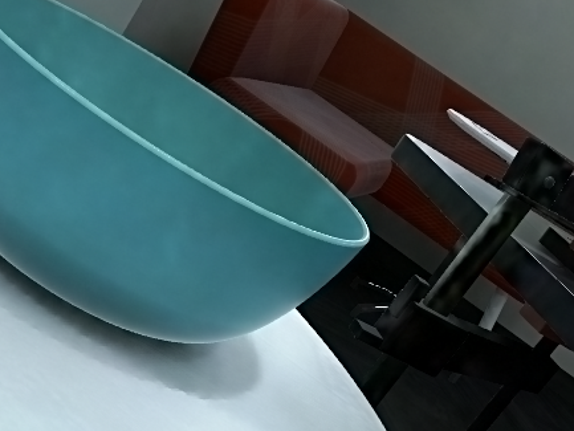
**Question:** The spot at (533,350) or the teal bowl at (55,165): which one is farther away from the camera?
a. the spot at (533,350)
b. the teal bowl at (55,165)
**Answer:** a

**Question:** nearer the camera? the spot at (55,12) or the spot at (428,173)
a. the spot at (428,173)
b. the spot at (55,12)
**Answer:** b

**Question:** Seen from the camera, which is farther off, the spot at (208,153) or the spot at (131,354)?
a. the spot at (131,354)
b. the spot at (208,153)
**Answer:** b

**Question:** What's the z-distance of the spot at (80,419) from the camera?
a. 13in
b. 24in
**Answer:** a

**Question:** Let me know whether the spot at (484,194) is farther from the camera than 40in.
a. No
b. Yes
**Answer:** a

